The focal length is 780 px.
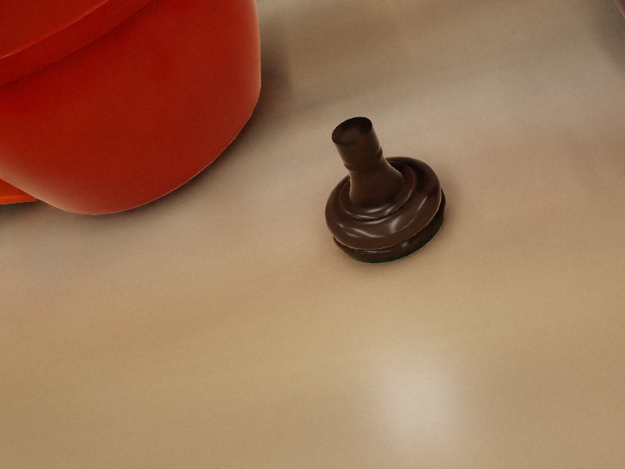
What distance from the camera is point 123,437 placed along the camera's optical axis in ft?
0.720

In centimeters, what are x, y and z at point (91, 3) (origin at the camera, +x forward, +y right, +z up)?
(35.4, -10.1, 10.5)

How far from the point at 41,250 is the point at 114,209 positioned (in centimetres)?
3.6

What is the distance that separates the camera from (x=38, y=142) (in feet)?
0.829

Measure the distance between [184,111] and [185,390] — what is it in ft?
0.316

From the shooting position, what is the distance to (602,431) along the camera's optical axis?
0.170 m

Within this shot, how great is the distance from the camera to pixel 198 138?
10.95 inches

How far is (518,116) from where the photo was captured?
0.253 metres

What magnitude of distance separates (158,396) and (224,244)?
59 mm

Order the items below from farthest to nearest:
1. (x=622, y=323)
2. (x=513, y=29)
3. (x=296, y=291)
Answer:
(x=513, y=29) > (x=296, y=291) > (x=622, y=323)

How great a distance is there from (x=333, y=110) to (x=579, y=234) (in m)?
0.116

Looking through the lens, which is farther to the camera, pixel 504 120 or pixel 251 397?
pixel 504 120

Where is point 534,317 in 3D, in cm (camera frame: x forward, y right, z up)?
(19.7, 5.6, -2.1)

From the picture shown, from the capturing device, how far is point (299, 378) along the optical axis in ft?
0.692

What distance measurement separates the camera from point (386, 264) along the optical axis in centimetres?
22.9

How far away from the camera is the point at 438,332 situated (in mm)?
204

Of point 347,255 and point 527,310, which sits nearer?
point 527,310

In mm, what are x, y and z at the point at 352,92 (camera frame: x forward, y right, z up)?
(298, 15, 54)

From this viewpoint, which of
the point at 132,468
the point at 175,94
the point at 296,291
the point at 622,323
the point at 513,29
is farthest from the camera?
the point at 513,29

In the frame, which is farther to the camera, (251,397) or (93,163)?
(93,163)

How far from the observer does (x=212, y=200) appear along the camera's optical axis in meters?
0.283

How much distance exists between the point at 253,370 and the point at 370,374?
0.036 metres

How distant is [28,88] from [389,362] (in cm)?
13.7
